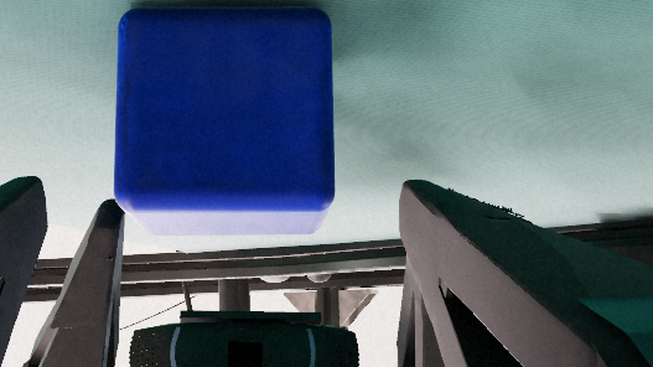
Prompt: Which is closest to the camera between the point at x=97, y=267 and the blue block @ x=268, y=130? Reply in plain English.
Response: Of the point at x=97, y=267 and the blue block @ x=268, y=130, the lower depth value goes to the blue block @ x=268, y=130.

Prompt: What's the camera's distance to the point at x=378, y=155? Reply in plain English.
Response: The estimated depth of the point at x=378, y=155 from the camera is 31.3 cm.

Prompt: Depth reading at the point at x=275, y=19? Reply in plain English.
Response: The depth of the point at x=275, y=19 is 16.8 cm.

